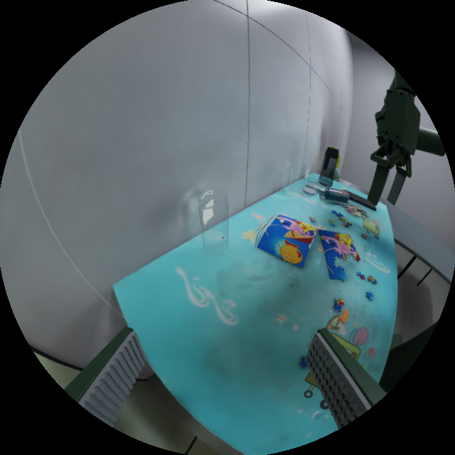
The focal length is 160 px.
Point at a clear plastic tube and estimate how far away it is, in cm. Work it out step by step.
Location: (213, 232)
Edge pixels: (199, 223), (228, 223)
Apparent span = 228 - 199 = 29 px
Real span ≈ 4.5 cm
Depth = focal length · real span / apparent span = 160 · 4.5 / 29 = 24.8 cm
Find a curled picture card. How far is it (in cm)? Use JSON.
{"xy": [288, 246], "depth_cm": 29.4}
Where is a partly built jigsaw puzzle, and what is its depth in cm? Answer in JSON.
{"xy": [339, 245], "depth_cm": 30.7}
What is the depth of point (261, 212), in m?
0.418
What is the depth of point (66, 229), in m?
0.140
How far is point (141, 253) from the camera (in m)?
0.259
